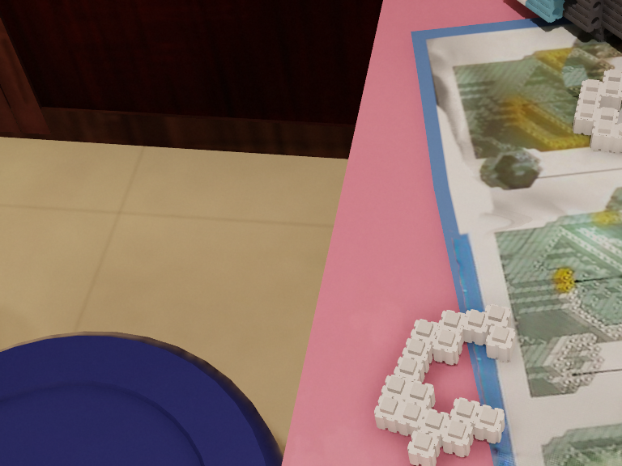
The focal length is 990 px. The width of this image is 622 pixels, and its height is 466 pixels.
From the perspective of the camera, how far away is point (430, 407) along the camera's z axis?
234 mm

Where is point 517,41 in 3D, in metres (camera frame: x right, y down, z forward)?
(0.066, -0.061, 0.316)

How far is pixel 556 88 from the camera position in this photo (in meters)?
0.301

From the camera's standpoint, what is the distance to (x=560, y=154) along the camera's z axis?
0.931 feet

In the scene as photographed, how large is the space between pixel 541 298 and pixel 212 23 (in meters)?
0.784

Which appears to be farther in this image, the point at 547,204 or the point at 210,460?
the point at 210,460

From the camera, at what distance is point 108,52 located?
104.6cm

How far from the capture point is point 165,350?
62.5cm

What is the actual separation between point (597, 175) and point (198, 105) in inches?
33.08

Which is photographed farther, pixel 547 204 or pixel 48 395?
pixel 48 395

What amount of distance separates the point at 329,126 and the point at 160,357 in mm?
496

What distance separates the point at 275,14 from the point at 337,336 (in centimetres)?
74.9

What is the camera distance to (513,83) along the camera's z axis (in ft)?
0.997

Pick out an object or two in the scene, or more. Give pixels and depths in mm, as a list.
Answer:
- white open block ring (440, 338): 240 mm

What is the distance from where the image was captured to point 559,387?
0.237 metres

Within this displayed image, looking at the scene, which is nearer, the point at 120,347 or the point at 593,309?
the point at 593,309

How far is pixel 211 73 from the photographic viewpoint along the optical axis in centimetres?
104.1

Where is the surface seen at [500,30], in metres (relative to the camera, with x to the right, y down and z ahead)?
(0.061, -0.065, 0.320)
